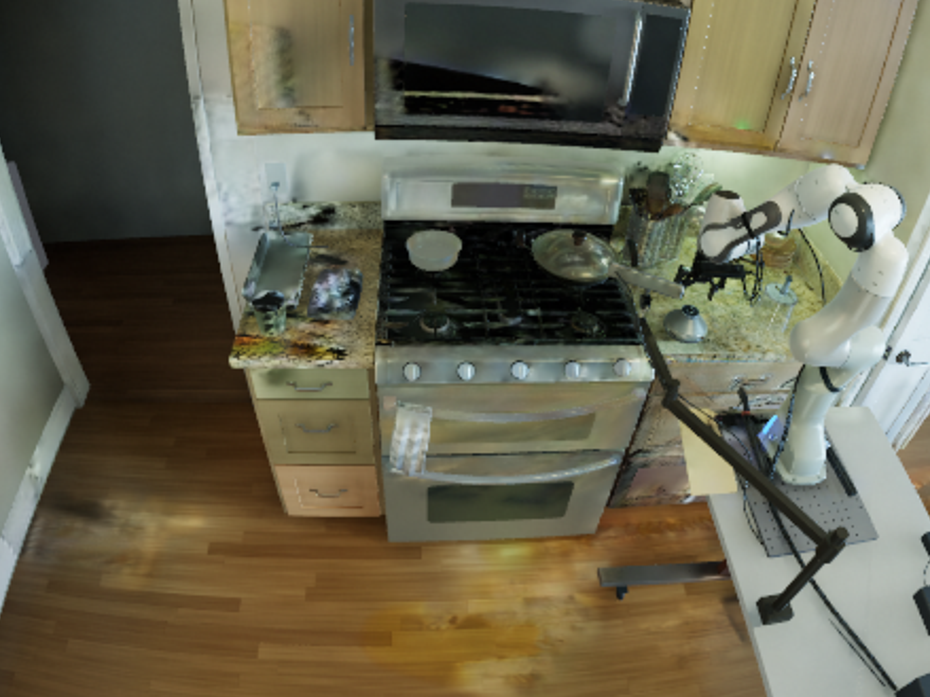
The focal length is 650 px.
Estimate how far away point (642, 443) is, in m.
2.065
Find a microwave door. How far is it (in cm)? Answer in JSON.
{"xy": [441, 34], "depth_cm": 139.8}
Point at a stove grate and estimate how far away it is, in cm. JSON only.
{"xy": [384, 323], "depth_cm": 178.1}
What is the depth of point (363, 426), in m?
1.909
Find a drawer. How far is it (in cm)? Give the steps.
Location: (337, 486)
Endpoints: (281, 490), (377, 490)
Size in pixels = 377 − 281 = 96 px
Real size ≈ 32.8 cm
Depth = focal length × real size ÷ size in pixels = 650 × 32.8 ÷ 96 = 222.1 cm
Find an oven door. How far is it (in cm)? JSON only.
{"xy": [484, 418], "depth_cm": 169.0}
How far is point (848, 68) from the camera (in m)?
1.553
